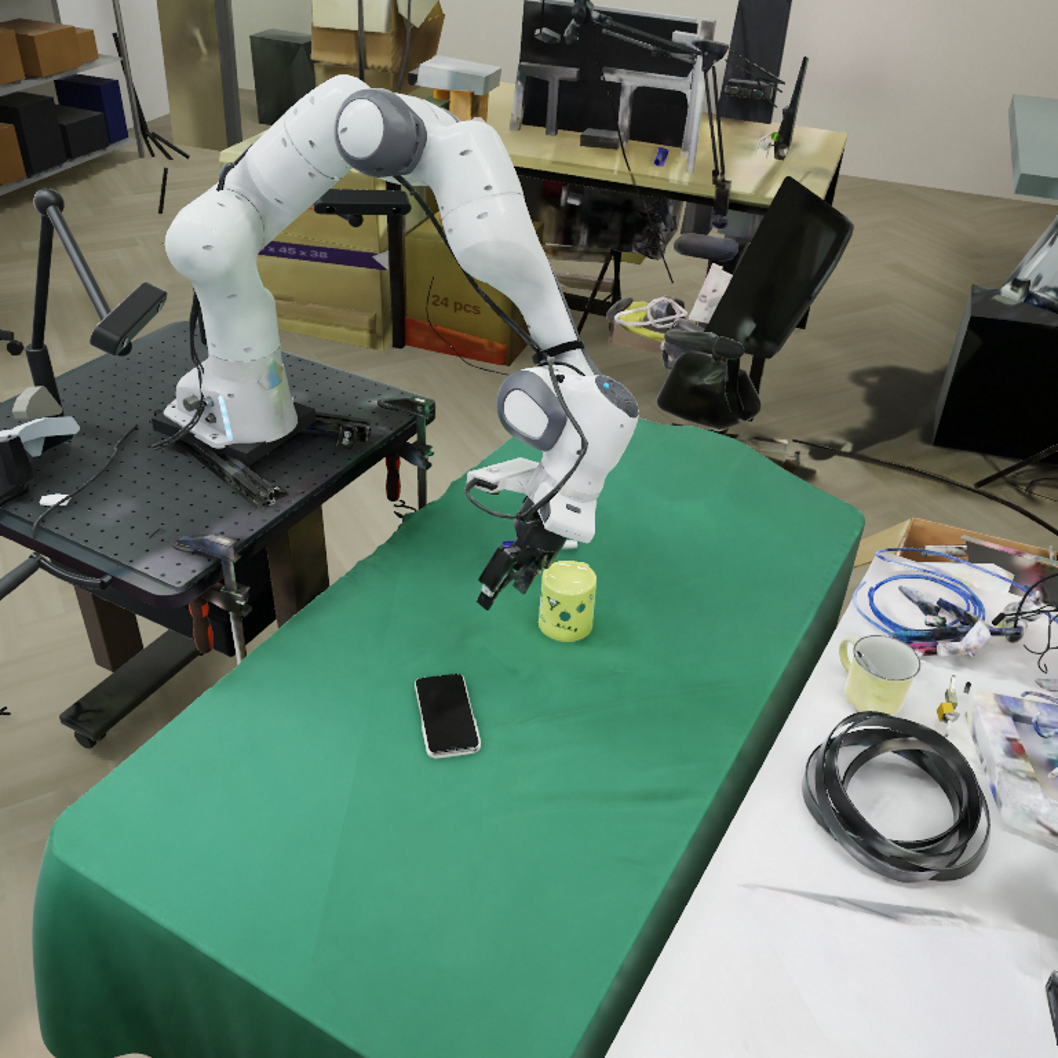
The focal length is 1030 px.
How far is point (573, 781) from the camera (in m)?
1.372
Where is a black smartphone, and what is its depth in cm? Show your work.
Location: (452, 700)
Edges: (421, 720), (472, 710)
Size in pixels = √((472 − 421)² + (720 − 710)²) = 52 px
True size ≈ 7.2 cm
Distance from the camera = focal length × true size / size in pixels = 1030 × 7.2 / 52 = 142.6 cm
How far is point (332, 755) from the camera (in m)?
1.390
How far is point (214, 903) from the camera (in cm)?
120.3
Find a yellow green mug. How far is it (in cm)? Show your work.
Location: (569, 577)
Edges: (564, 641), (570, 560)
Size in pixels = √((570 − 564)² + (641 − 560)²) = 81 px
True size ≈ 12.6 cm
Distance from the camera = focal length × true size / size in pixels = 1030 × 12.6 / 81 = 160.2 cm
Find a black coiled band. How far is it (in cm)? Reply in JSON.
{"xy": [843, 834], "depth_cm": 131.0}
